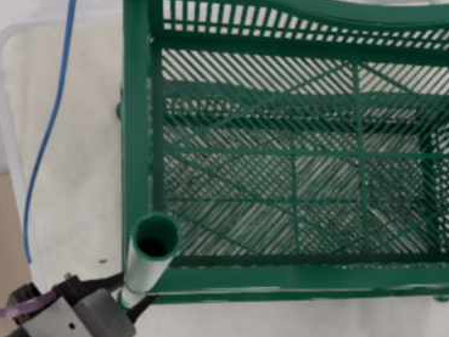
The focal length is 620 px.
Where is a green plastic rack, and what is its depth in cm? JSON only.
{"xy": [262, 269], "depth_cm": 45.1}
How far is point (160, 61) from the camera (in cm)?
52.1
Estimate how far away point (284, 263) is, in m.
0.52
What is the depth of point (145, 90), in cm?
45.2
